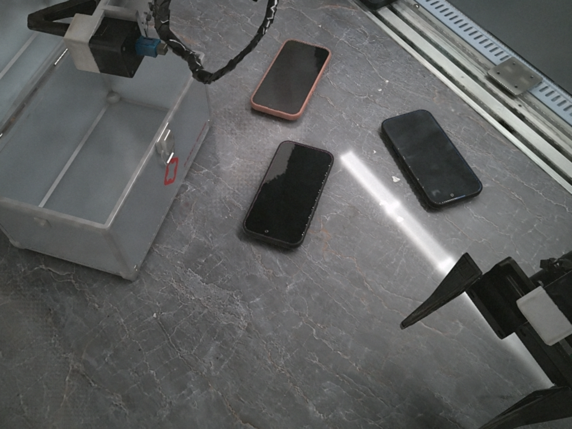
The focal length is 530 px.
Does the pink phone case located at (274, 112) appear deeper in the image than the black rounded rectangle located at (262, 238)? Answer yes or no. Yes
If you measured from the camera, how much farther would the metal plate located at (516, 75) be than pixel (514, 386)? 223 mm
Would you say pixel (174, 122) lies more than 1000 mm from where the camera is? Answer yes or no. No
Find the depth of pixel (311, 377). 537 mm
Find the distance between pixel (138, 120) and the camera. 711 mm
How far away from the viewer does pixel (354, 412) sit? 519 mm
How far away from the viewer does pixel (428, 264) sit? 608 mm
Estimate depth: pixel (468, 390). 532 mm
